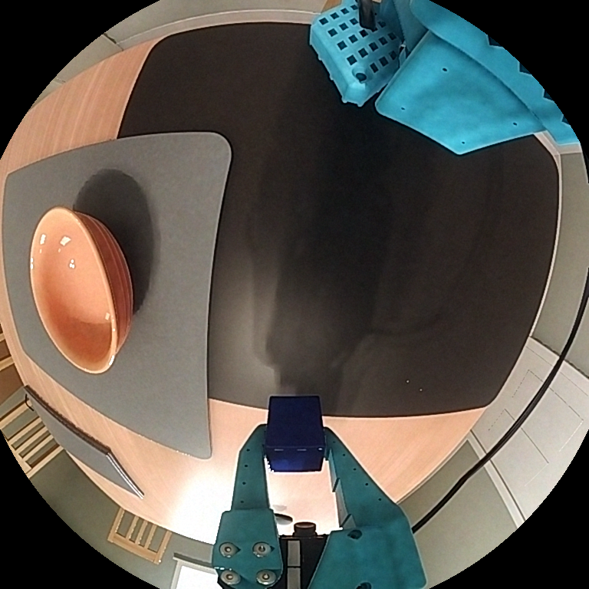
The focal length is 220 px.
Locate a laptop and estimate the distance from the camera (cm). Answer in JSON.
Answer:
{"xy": [98, 452], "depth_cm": 20.1}

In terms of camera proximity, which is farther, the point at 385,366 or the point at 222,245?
the point at 385,366

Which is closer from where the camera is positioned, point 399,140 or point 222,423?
point 399,140

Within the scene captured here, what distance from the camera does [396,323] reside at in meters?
0.132

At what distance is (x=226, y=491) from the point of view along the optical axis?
21.8 centimetres

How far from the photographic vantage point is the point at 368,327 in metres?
0.133

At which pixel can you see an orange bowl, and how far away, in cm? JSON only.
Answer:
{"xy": [73, 261], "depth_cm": 10.5}

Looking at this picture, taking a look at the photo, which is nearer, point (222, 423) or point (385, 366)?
point (385, 366)

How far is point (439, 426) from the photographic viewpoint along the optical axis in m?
0.171

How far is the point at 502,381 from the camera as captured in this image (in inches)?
6.07

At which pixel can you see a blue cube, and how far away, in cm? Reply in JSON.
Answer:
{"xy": [296, 435], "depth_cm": 9.1}

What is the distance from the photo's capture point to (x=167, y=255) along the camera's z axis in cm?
11.8

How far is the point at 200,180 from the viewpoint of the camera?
0.105 m

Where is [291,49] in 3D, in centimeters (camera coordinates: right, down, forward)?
(-0.2, -15.4, 7.9)

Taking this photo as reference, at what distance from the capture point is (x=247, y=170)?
106mm

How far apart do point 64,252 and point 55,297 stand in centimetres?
3.5

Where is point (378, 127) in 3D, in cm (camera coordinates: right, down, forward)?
(4.8, -9.6, 9.7)

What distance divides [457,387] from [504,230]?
139 millimetres

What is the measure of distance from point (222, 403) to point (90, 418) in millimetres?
258

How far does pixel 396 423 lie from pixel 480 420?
1851mm
